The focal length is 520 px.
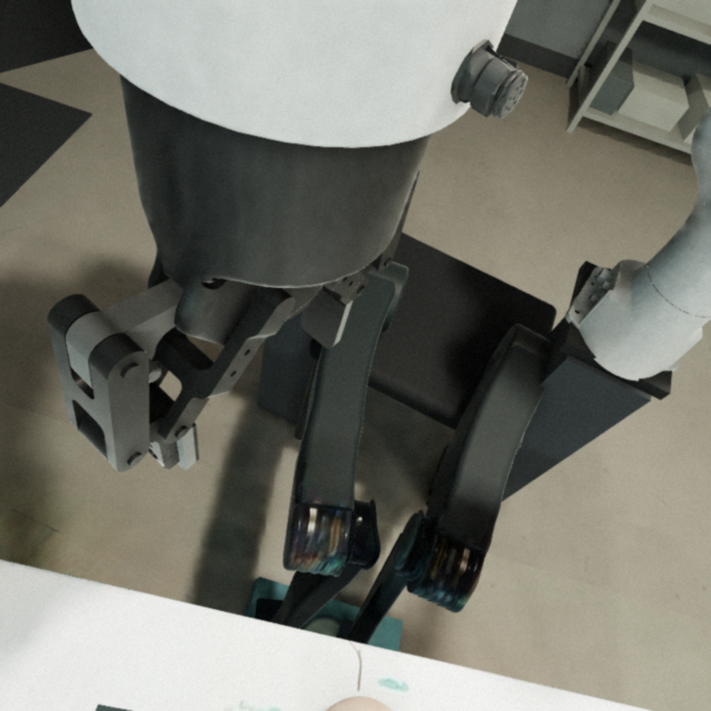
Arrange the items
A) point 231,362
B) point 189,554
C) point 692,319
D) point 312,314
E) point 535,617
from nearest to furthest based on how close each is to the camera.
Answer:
point 231,362, point 312,314, point 692,319, point 189,554, point 535,617

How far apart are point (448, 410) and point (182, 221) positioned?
868mm

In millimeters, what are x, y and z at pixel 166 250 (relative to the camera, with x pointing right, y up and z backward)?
(-50, 27, -135)

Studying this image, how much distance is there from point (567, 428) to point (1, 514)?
1165 millimetres

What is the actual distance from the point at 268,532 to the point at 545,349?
2.441 ft

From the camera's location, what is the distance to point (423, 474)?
4.468 ft

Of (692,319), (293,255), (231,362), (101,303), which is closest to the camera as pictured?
(293,255)

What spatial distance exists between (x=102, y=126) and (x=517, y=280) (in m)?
1.559

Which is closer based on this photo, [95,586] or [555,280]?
[95,586]

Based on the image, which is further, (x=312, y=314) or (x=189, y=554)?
(x=189, y=554)

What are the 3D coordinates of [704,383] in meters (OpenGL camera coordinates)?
(1.190, -0.096, -1.762)

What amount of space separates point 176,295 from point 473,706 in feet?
1.518

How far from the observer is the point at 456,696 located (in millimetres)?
446

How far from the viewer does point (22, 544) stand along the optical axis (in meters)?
1.083

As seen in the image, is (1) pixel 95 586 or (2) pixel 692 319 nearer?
(1) pixel 95 586

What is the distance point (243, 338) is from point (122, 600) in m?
0.377

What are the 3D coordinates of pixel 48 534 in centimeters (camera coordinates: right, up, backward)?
(-65.4, -38.2, -110.3)

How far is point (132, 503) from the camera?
1173 millimetres

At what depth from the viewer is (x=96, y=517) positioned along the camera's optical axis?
114.0 cm

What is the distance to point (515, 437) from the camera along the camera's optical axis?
0.808 meters

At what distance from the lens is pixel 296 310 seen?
19.6cm

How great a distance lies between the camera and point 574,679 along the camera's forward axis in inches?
46.11

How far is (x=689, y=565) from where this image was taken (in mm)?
1384
